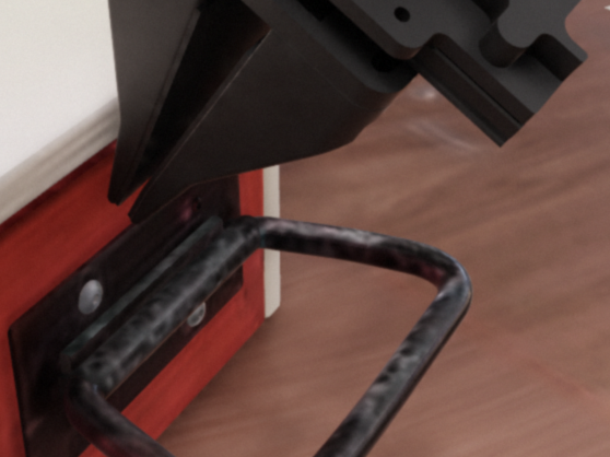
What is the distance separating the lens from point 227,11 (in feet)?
0.658

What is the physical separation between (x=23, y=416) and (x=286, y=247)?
79 mm

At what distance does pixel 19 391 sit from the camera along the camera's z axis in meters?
0.238

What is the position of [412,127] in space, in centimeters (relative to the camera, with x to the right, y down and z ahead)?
(3.8, -3.6, 43.1)

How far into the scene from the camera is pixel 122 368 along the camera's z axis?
0.821 feet

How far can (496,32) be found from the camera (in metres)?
0.165

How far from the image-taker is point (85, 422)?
0.776 ft

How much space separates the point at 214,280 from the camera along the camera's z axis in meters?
0.277

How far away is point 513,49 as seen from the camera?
0.541 ft

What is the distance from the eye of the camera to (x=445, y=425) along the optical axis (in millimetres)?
301

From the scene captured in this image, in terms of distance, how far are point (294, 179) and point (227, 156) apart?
193 mm

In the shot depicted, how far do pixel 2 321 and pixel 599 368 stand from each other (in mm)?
163

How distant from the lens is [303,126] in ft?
0.621

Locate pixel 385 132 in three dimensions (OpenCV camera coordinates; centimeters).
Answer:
(2.8, -3.4, 42.7)

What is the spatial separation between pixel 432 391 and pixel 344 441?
82 mm

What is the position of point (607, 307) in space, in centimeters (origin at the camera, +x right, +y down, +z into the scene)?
(8.5, 2.2, 34.2)
